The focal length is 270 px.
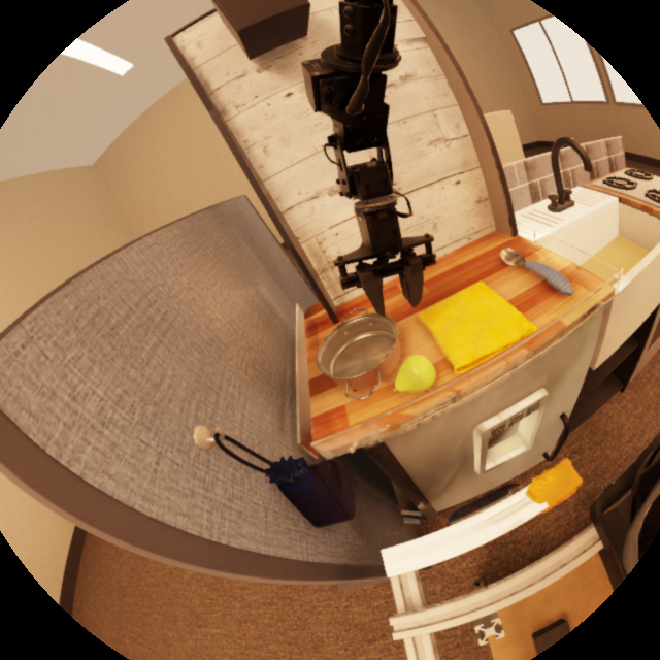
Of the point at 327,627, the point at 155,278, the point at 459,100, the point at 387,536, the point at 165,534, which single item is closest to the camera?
the point at 165,534

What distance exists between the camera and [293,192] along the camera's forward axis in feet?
1.075

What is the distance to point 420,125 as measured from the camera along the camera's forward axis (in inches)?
11.26

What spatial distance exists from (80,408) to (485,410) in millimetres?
358

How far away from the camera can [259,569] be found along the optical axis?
12.3cm

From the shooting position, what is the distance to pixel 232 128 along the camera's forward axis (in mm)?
265

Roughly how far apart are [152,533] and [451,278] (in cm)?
40.9

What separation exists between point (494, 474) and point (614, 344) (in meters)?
0.339

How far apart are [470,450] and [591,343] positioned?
0.747 feet

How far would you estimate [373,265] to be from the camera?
233mm

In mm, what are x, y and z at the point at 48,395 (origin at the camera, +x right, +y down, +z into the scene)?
(-135, 31, 73)

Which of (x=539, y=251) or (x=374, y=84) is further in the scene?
(x=539, y=251)

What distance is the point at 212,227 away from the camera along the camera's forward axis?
1.226 feet

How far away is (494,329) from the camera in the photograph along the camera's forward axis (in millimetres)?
238

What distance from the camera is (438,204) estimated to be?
1.166 ft

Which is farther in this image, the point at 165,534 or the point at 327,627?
the point at 327,627

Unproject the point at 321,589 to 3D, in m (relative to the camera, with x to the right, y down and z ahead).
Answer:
(-0.023, 0.690, 0.468)
